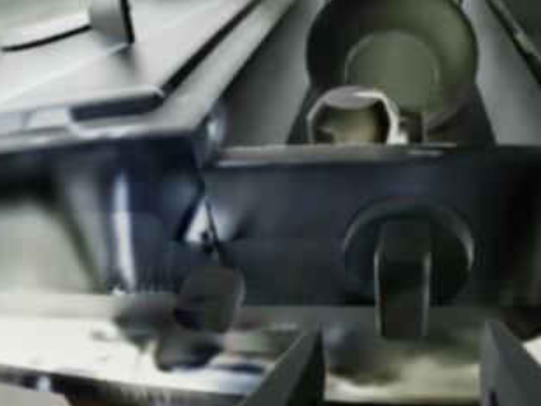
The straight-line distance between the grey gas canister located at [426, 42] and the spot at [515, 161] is 8.0 cm.
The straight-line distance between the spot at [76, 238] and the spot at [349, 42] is 11.4 cm.
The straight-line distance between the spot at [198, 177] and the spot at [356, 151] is 4.0 cm.
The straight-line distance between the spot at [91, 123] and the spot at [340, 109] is 7.0 cm.
